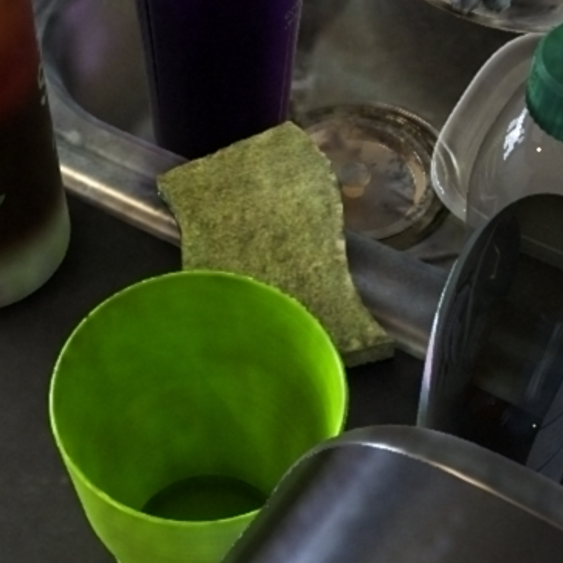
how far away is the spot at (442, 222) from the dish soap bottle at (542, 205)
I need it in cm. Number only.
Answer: 41
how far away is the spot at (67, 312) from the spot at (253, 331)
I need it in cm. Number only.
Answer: 14
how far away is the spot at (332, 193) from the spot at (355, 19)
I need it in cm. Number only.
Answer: 29
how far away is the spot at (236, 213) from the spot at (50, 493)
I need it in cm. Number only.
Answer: 14
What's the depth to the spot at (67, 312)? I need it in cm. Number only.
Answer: 56
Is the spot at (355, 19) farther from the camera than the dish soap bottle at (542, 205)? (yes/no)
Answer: yes
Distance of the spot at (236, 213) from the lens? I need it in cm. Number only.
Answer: 57
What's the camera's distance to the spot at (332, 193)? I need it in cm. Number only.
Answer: 57
